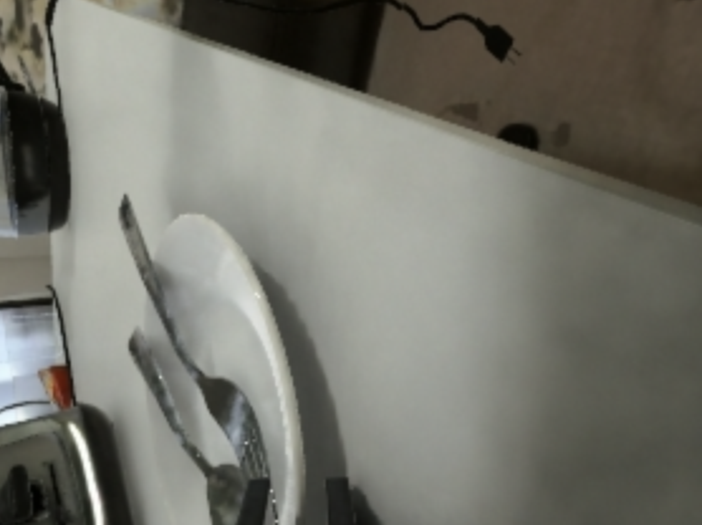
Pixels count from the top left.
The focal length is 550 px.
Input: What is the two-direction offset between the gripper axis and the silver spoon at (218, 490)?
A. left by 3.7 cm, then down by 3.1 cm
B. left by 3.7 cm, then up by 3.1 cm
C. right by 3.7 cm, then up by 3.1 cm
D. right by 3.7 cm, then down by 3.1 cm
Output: A
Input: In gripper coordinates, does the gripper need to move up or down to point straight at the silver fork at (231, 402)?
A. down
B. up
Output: B
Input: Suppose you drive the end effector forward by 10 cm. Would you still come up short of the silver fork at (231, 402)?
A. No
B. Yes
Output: A
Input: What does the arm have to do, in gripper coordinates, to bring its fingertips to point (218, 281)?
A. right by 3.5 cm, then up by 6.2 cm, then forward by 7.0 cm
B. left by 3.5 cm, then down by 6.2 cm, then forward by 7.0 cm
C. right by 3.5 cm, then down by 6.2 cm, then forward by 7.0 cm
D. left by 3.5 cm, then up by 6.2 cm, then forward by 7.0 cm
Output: D
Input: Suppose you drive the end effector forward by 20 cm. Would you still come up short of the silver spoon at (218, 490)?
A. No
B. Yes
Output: A
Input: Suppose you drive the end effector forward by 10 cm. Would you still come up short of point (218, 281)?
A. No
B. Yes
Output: A
